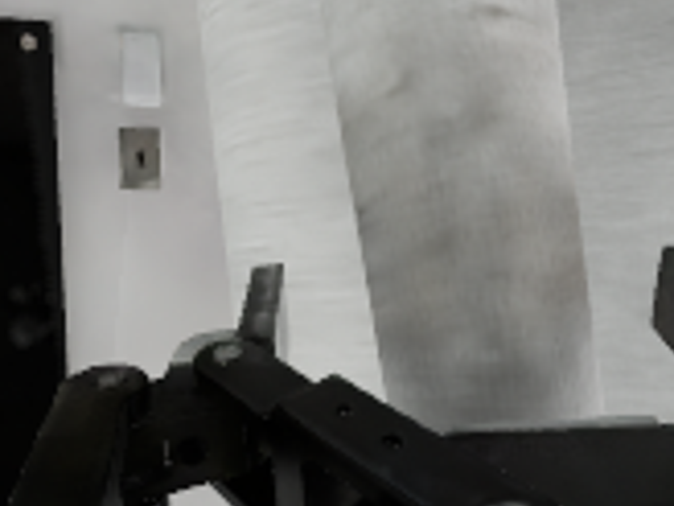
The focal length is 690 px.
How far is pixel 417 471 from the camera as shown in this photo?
81 millimetres

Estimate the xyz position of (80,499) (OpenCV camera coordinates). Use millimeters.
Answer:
(-32, 31, 85)

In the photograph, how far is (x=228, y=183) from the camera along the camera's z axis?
0.749 ft

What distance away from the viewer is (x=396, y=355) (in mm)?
128

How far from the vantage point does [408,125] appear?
0.400 feet

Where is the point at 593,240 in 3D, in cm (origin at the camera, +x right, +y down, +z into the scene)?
(9.2, -0.4, 24.9)

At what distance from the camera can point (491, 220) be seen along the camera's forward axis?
120 millimetres

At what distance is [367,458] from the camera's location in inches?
3.28

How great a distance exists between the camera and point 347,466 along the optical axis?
8.5 cm

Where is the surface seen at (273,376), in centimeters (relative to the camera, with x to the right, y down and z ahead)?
(-1.0, 2.0, 10.9)

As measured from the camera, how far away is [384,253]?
0.128m

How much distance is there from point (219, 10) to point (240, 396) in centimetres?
15.4

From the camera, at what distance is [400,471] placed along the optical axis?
8.1 centimetres
